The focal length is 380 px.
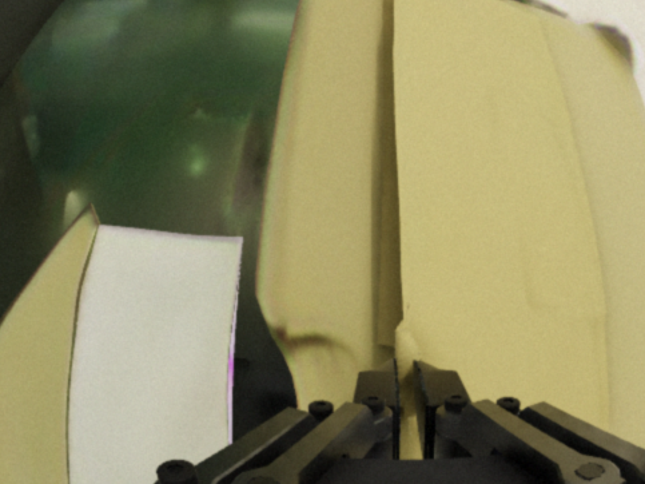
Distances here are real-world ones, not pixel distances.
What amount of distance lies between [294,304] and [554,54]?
372 mm

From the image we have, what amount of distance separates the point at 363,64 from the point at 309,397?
0.258 meters

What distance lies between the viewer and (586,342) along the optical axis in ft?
0.685

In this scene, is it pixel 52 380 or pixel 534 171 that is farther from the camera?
pixel 52 380

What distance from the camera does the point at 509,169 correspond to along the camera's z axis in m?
0.235

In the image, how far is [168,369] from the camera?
30.5 cm

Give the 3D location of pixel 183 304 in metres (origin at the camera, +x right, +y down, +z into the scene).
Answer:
(-0.127, 0.056, 0.331)

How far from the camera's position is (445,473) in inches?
2.37

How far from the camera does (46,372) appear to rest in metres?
0.312

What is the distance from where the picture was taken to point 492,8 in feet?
1.051

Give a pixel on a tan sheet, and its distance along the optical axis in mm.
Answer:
(27, 363), 318 mm

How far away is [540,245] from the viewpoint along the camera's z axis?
0.722 ft

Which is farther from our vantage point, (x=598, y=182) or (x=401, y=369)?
(x=598, y=182)

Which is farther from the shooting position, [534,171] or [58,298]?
[58,298]

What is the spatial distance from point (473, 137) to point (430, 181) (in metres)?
0.063

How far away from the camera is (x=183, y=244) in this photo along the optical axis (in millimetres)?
359

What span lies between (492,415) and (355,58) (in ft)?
0.991

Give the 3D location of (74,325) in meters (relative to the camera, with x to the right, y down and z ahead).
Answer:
(-0.258, 0.087, 0.334)
